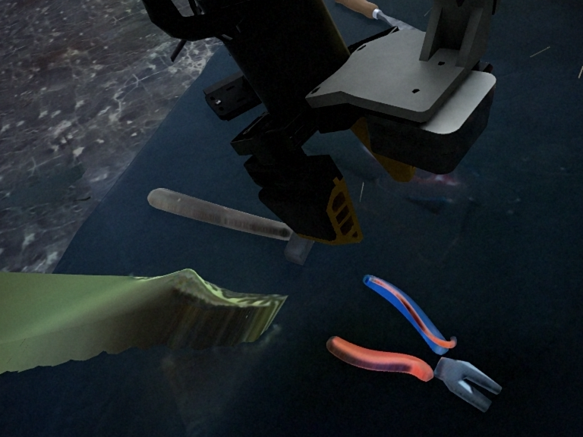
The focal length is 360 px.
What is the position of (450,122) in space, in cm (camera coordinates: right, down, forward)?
(6.1, -3.7, 13.9)

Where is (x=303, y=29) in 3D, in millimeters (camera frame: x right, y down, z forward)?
(6, -92, 177)

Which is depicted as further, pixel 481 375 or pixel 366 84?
pixel 481 375

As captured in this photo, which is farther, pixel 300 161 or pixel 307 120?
pixel 300 161

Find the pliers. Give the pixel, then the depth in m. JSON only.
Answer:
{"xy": [463, 390], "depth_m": 0.316}

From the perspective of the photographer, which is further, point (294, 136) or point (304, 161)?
point (304, 161)

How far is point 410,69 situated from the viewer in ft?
0.503

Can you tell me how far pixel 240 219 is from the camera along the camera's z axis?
0.446 m

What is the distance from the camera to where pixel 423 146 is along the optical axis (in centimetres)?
14.6

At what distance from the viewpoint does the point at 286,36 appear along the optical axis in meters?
0.176

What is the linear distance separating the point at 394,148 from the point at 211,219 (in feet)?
1.099

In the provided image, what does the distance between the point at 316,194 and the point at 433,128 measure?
6.9cm

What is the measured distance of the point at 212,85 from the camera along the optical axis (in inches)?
25.02

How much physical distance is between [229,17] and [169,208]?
1.175ft

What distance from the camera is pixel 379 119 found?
152mm

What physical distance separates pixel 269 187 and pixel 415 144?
0.104 m

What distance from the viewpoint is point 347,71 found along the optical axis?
17.5 cm

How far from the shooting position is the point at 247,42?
0.591ft
